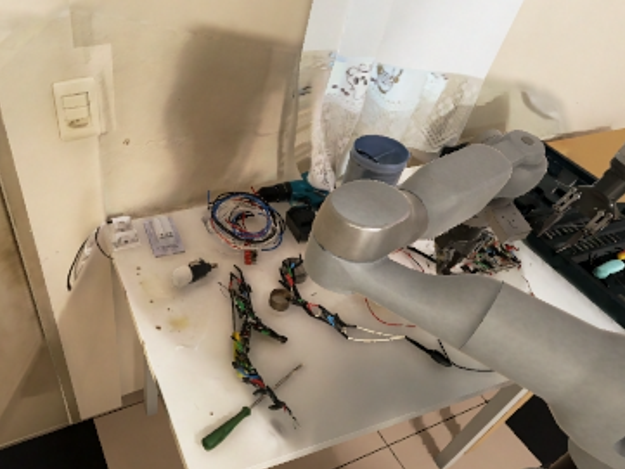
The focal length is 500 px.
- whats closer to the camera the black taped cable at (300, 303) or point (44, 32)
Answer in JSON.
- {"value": "point (44, 32)"}
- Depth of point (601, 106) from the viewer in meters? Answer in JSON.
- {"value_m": 2.09}
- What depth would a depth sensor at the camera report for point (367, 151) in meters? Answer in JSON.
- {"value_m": 1.37}
